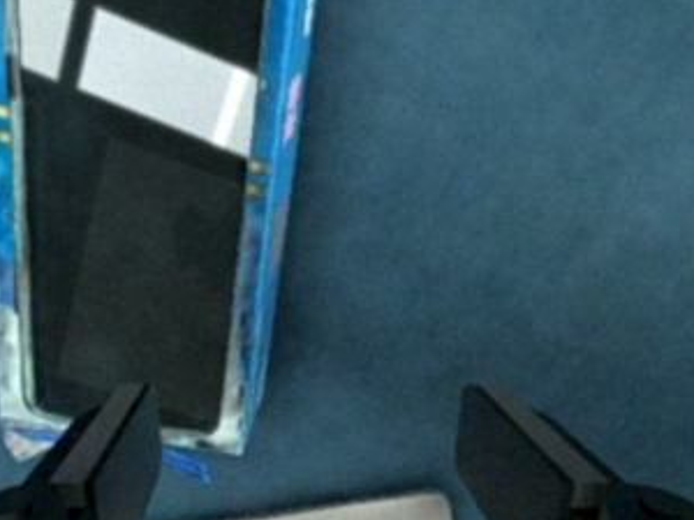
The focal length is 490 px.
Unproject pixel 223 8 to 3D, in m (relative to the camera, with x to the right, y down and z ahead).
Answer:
(-0.038, -0.068, 0.145)

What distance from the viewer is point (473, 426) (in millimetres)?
102

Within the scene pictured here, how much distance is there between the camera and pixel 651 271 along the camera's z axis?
244 mm

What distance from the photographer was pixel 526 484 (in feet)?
0.27

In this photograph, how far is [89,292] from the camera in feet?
0.51

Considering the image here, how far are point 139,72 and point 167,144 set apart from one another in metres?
0.02

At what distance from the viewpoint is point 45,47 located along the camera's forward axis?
5.48 inches

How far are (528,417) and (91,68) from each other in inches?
5.73

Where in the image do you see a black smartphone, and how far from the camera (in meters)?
[139, 21], 0.142 meters

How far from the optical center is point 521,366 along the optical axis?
24.6cm

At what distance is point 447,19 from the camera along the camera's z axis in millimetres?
207

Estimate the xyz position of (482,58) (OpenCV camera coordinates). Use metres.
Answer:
(0.046, -0.073, 0.212)

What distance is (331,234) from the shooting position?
0.22 meters

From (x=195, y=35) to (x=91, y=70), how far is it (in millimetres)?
32
